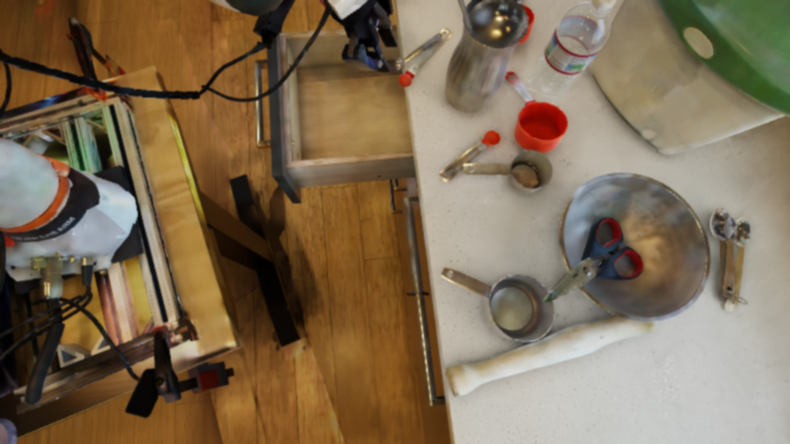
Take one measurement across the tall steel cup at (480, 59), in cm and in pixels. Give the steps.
Physical size ≈ 7.8 cm
Opposite edges: (453, 52), (508, 68)
Apparent size = √((508 - 453)² + (68 - 52)²) = 57 px
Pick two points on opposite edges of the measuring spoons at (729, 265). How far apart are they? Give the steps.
Physical size ≈ 14.0 cm
Opposite edges: (729, 215), (729, 311)
Apparent size = 311 - 215 = 96 px
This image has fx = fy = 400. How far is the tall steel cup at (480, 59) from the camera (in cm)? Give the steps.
Distance = focal length · physical size / apparent size = 400 · 7.8 / 57 = 54.7 cm
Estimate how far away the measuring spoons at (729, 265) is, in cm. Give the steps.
Distance = focal length · physical size / apparent size = 400 · 14.0 / 96 = 58.3 cm
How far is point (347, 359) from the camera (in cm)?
140.5
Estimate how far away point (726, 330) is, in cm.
56.5
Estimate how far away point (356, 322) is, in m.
1.437
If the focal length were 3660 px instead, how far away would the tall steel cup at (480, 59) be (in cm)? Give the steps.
Distance = focal length · physical size / apparent size = 3660 · 7.8 / 57 = 500.8 cm
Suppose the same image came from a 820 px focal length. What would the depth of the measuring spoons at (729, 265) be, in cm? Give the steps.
Distance = focal length · physical size / apparent size = 820 · 14.0 / 96 = 119.6 cm
